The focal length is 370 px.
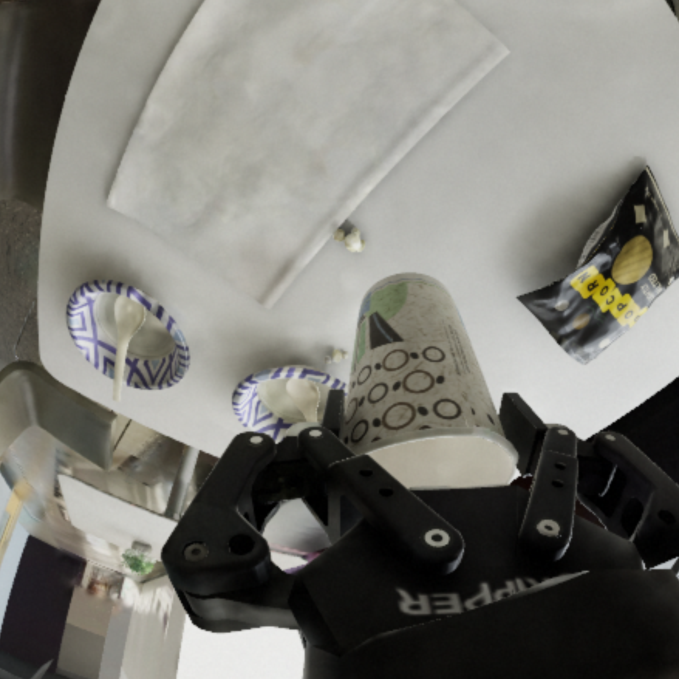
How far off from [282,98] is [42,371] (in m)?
1.27

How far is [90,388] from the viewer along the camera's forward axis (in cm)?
45.6

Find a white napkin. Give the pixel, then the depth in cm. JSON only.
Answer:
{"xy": [201, 167], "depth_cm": 25.0}

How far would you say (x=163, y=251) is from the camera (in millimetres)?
304

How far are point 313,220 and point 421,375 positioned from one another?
180 millimetres

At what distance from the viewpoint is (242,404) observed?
1.286 feet

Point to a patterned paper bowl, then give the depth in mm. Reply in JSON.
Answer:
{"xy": [150, 345], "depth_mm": 385}

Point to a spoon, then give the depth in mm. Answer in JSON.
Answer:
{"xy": [124, 308], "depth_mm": 343}

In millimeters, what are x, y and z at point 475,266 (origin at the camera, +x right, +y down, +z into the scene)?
(116, -63, 299)

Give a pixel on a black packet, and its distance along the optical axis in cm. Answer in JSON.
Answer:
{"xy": [651, 245], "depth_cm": 22.4}

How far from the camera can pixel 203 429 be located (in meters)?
0.50

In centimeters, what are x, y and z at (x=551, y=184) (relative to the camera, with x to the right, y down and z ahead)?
(16.5, -12.3, 24.1)

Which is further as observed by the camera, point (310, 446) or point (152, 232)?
point (152, 232)

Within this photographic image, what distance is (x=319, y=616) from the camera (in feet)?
0.18

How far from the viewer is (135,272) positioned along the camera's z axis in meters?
0.32

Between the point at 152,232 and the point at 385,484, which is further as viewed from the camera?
the point at 152,232

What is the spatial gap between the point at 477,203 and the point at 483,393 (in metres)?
0.18

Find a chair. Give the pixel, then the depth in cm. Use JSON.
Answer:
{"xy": [44, 399], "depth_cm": 106.3}

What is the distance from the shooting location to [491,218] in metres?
0.27

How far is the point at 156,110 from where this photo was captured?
0.22 m

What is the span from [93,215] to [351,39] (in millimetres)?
262

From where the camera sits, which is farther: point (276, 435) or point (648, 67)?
point (276, 435)
